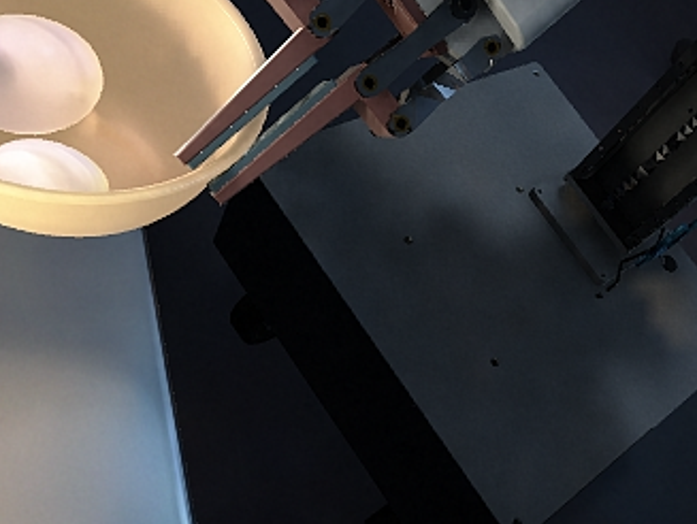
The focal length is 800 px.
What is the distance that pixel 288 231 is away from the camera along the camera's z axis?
0.964m

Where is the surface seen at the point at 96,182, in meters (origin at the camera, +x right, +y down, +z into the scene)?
(-0.094, -0.029, 0.318)

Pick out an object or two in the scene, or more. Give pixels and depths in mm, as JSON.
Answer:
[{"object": "boiled egg", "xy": [7, 60], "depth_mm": 318}]

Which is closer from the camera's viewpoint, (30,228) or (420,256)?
(30,228)

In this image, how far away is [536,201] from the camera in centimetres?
111.3

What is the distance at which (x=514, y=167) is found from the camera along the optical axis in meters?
1.142

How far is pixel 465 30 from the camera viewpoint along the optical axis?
302 millimetres

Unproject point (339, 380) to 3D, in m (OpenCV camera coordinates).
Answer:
(-0.009, 0.149, 1.000)

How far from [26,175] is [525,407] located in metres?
0.743

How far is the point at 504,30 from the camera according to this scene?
1.001 ft

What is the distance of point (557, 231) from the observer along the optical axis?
110.0cm

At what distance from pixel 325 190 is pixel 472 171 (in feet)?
0.756

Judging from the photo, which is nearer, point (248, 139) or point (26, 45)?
point (248, 139)

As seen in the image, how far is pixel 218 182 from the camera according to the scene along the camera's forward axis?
0.955 feet

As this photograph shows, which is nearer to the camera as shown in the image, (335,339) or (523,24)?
(523,24)

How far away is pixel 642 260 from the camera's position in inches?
40.86

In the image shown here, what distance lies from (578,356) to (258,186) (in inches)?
17.99

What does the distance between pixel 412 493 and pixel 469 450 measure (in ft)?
0.411
